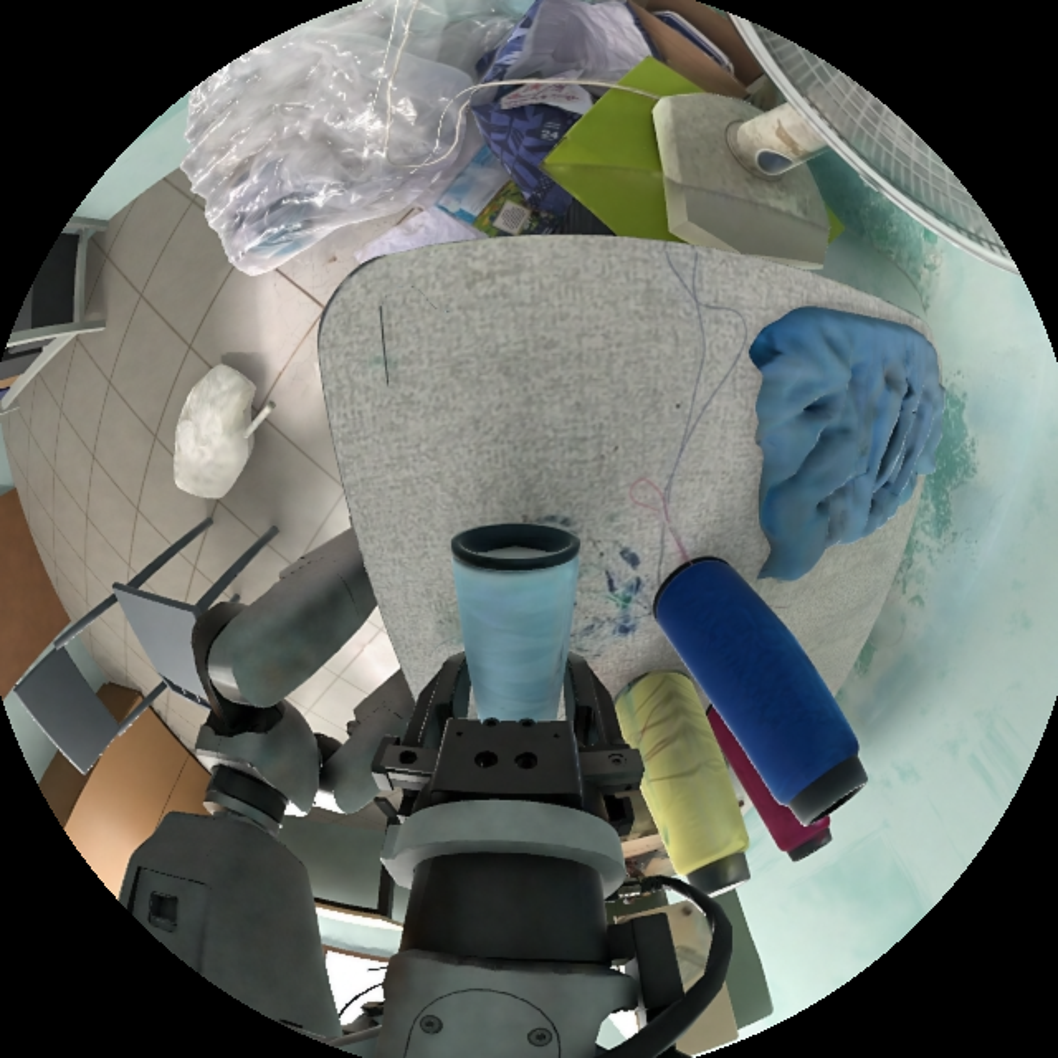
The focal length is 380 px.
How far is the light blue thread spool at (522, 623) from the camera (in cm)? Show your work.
True size ≈ 4.3 cm
Opposite edges: (461, 623), (571, 623)
Size in the image = 571 − 461 = 110 px
Distance = focal length × true size ÷ size in the image = 380 × 4.3 ÷ 110 = 14.9 cm
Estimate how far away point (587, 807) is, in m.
0.08
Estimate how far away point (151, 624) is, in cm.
53.3
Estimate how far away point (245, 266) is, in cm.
49.6
